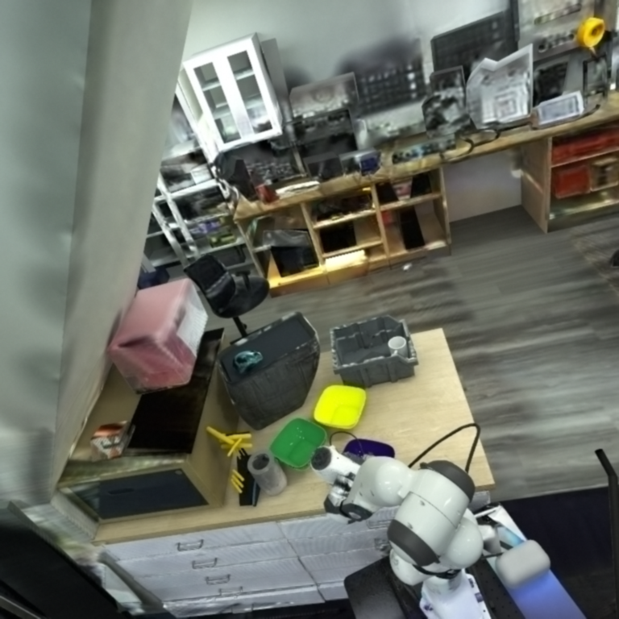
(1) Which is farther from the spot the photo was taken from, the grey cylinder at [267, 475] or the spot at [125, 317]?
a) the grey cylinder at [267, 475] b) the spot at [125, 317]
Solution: b) the spot at [125, 317]
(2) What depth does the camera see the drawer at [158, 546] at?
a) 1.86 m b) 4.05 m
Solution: a) 1.86 m
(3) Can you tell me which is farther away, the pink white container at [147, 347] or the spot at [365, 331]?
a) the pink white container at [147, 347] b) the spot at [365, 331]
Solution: b) the spot at [365, 331]
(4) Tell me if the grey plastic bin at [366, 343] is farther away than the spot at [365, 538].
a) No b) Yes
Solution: b) Yes
